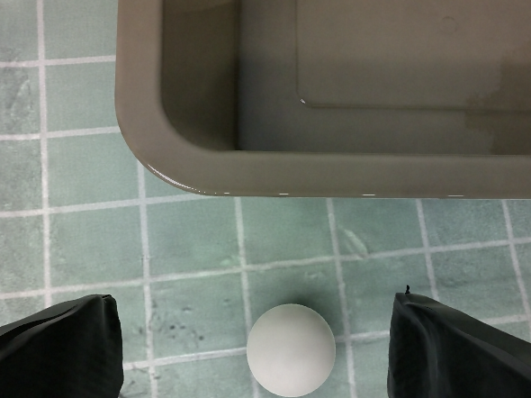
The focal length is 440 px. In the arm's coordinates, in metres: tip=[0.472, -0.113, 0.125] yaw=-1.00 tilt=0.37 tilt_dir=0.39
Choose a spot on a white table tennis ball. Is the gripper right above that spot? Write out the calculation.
White table tennis ball: pixel (290, 359)
Going straight down, the gripper lands at: (259, 303)
Offset right in the picture ≈ 0.013 m
Offset up in the picture ≈ -0.021 m
Picture right, in the arm's axes = (cos(yaw), sin(yaw)) = (cos(-1.00), sin(-1.00)) = (0.540, -0.841)
Picture up, in the arm's axes = (-sin(yaw), cos(yaw)) = (0.841, 0.540)
Move = offset right · picture right + offset up · picture up = 0.013 · (0.540, -0.841) + (-0.021) · (0.841, 0.540) = (-0.011, -0.022) m
Goal = tip + move = (0.472, -0.113) + (-0.011, -0.022) = (0.461, -0.135) m
Length of the move = √((-0.011)² + (-0.022)²) = 0.025 m
Lined up (within 0.02 m)? 0.025 ≥ 0.02, so no
